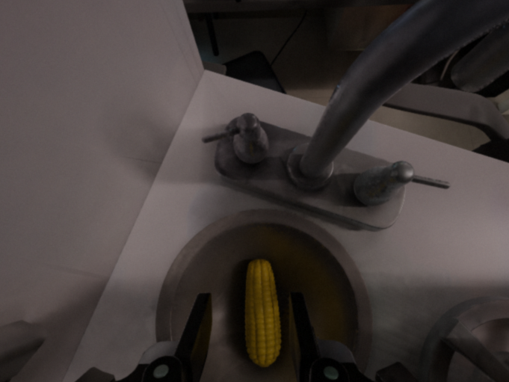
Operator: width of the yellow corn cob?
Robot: 0.030 metres
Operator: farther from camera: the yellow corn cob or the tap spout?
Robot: The yellow corn cob
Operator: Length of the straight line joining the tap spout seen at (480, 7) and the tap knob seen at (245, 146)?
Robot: 0.132 metres
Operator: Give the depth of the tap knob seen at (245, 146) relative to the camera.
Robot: 0.180 metres
